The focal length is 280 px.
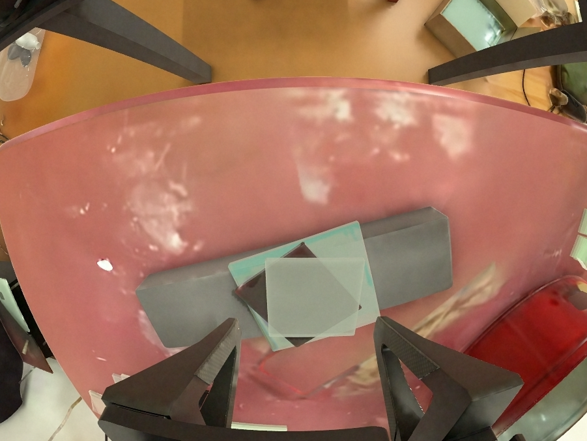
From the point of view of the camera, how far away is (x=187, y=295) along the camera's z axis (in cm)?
16.0

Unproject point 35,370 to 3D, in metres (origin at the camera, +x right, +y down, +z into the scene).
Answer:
(-1.291, 0.733, 0.818)

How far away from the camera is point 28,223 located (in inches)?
6.62

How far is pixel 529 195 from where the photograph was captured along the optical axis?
0.530 feet

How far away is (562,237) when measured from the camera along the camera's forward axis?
0.567ft

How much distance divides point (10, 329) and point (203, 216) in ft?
4.078

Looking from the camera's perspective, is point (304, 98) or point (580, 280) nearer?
point (304, 98)

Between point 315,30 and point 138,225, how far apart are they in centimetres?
67.0

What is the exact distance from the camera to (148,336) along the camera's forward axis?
20.0 centimetres

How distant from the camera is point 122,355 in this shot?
8.26 inches

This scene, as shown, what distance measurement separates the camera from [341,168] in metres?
0.159

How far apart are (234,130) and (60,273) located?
0.199m

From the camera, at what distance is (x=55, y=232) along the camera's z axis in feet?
0.561

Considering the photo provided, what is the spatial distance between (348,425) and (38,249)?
354mm

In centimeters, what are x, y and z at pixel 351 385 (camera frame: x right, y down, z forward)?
(5.2, 14.7, 21.6)

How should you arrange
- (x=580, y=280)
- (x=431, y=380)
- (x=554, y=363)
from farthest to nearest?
1. (x=580, y=280)
2. (x=554, y=363)
3. (x=431, y=380)

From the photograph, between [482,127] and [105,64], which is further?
[105,64]

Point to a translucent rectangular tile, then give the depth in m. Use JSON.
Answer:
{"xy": [313, 310], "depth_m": 0.151}
